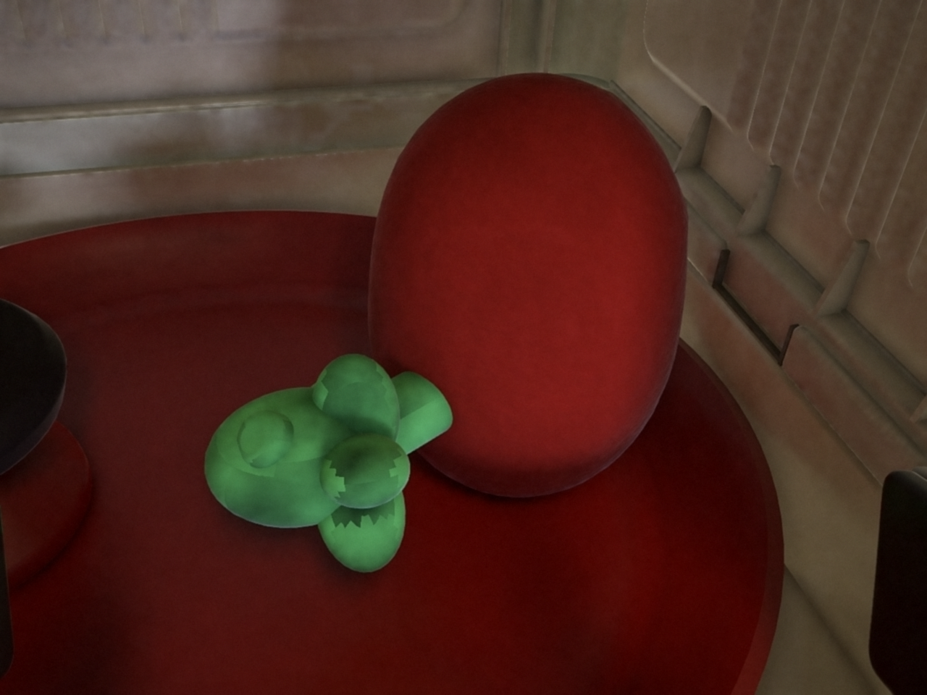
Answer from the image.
Question: How big is the sideways gap from the hand to the red ovoid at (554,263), and which way? Answer in a sentence.
Answer: In the left-right direction, the red ovoid is displaced from the claw by 2.0 cm to the right.

Question: Tell me the end-effector-frame translation to the spot at (153,141). Answer in a sentence.
Answer: To land the fingertips on the spot at (153,141), translate the gripper 9.6 cm to the left, 4.7 cm up and 20.1 cm forward.

Question: In the wrist camera image, does the gripper need to move up or down to point straight at the red ovoid? Answer in a sentence.
Answer: In the camera picture, the vertical way to aim at the red ovoid is up.

Question: Sideways move to line up with the spot at (506,258), please. Answer in a sentence.
Answer: The left/right gap between the gripper fingers and the spot at (506,258) measures 1.1 cm to the right.

Question: Would the hand remain short of the red ovoid following a 20 cm forward move along its axis?
Answer: Nope

